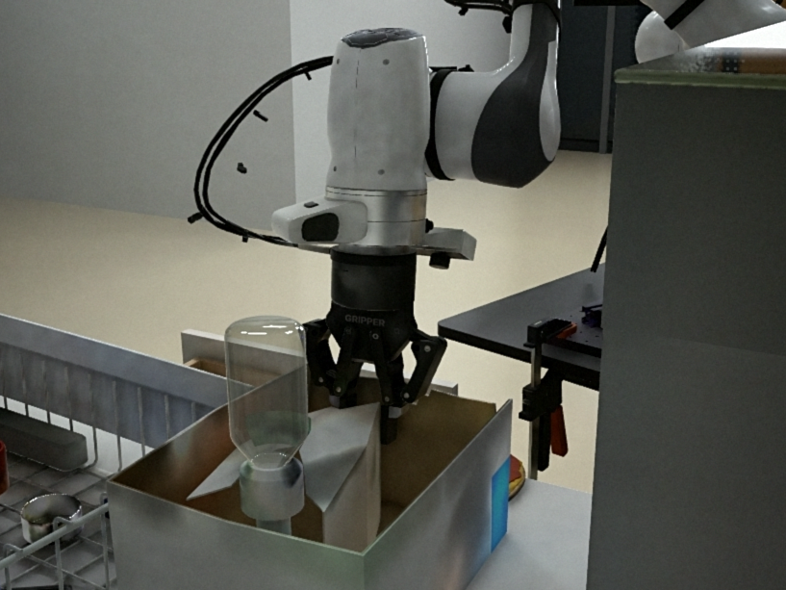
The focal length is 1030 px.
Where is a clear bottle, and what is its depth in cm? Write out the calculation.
Position in the image: (270, 401)
Edges: (230, 428), (310, 423)
Size in the image = √((310 − 230)² + (428 − 423)²) = 80 px
Real size ≈ 6.0 cm
Depth = focal length × real size ÷ size in the image = 1030 × 6.0 ÷ 80 = 77.2 cm
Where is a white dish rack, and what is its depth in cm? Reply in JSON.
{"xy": [50, 380], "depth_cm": 108.9}
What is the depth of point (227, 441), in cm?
87.1
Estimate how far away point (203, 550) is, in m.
0.710
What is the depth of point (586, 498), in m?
0.980
